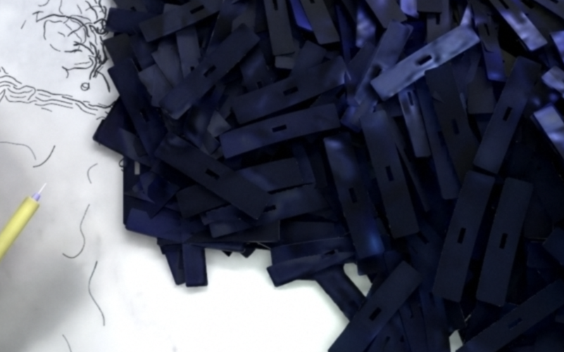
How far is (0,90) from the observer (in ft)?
2.798

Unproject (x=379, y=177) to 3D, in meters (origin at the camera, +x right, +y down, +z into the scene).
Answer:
(0.074, 0.001, 0.782)

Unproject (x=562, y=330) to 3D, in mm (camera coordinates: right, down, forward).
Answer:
(212, 117, 779)

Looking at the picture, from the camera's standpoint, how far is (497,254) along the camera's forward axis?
77.2 cm

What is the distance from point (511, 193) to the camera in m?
0.777

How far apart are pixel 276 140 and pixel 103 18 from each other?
20.0 centimetres

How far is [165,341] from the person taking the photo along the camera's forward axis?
78.1cm

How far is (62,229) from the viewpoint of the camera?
81.1 centimetres

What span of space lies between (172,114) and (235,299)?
0.501ft

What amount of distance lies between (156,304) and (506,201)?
0.913 ft

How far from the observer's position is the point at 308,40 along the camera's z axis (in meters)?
0.836

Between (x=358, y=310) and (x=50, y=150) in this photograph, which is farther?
(x=50, y=150)

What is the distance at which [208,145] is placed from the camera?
31.83 inches

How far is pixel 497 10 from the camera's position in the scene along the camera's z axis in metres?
0.820

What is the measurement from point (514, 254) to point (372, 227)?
0.352 ft
